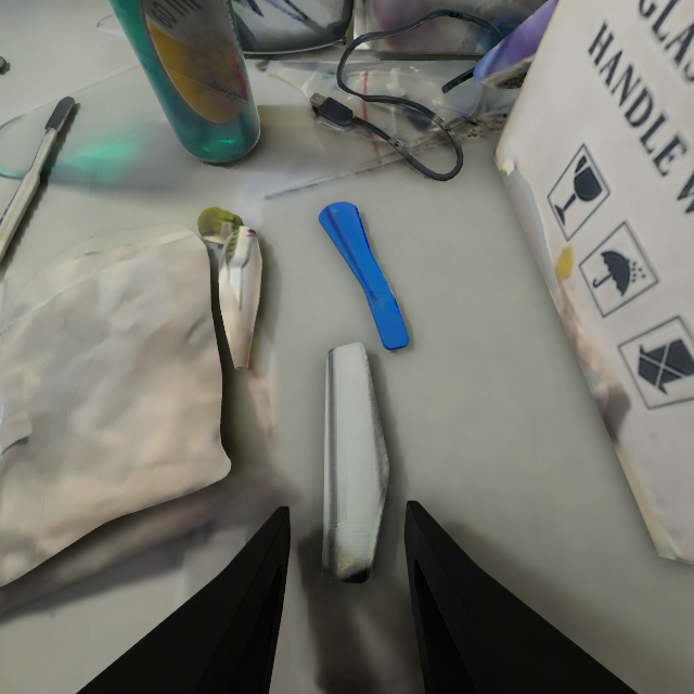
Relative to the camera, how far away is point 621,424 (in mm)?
117

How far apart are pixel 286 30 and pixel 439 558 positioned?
0.787 feet

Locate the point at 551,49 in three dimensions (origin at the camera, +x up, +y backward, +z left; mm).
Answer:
(103, -121, -71)

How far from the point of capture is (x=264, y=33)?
0.18 metres

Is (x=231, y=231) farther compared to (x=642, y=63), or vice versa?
(x=231, y=231)

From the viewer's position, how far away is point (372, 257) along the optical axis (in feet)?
0.47

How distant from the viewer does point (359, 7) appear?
0.587ft

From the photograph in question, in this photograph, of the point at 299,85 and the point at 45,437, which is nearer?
the point at 45,437

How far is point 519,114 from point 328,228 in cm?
9.1

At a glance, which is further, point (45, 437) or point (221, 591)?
point (45, 437)

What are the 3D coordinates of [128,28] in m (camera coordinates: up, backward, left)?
(0.107, -0.119, 0.074)

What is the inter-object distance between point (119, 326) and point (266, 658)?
0.369ft

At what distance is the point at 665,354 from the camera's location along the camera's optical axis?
9.7 cm

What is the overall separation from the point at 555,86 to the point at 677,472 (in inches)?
5.11

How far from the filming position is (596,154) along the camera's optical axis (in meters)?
0.11

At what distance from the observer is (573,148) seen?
0.12 metres

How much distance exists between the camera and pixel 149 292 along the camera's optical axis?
13.4 cm
